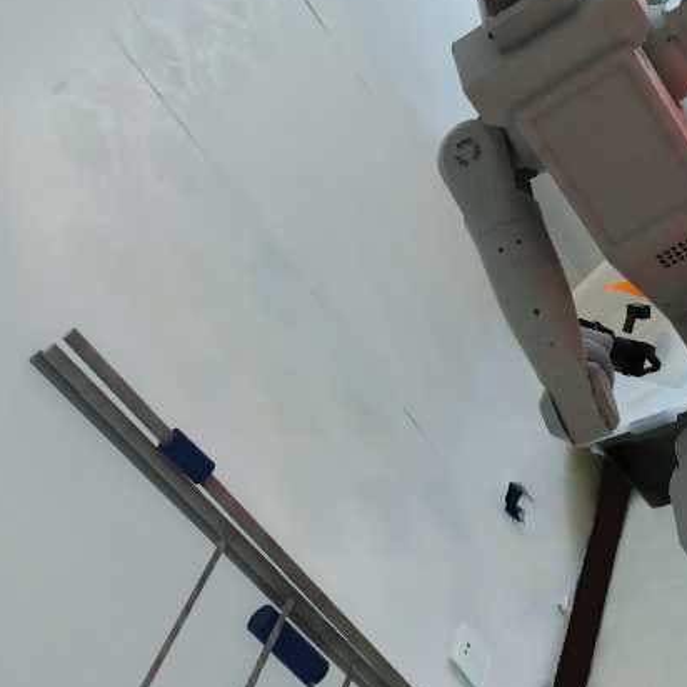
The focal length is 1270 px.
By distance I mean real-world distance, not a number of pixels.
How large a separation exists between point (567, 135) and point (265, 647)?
81.5cm

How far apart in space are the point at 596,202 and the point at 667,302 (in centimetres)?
28.9

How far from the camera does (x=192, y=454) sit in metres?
1.712

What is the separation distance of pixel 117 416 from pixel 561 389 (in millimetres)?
655

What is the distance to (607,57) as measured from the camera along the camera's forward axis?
169.1 centimetres

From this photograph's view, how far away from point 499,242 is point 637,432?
31.65 inches

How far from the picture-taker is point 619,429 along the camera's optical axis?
101.97 inches

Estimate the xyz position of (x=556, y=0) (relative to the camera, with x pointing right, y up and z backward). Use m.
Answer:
(0.284, 0.459, -1.688)

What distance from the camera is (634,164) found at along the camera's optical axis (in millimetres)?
1762

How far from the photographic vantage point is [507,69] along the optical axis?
172.1cm

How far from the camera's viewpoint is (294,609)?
1825 millimetres

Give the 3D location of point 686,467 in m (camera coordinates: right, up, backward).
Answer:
(0.577, -0.209, -2.134)

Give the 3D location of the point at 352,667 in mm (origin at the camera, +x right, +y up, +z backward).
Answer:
(13, -468, -1842)

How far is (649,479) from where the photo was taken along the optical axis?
267.4cm

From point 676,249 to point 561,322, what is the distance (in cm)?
19.9

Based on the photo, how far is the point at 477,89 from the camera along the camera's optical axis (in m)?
1.740

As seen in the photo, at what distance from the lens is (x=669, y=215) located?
1.793 m

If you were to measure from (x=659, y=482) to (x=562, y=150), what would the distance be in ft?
3.703
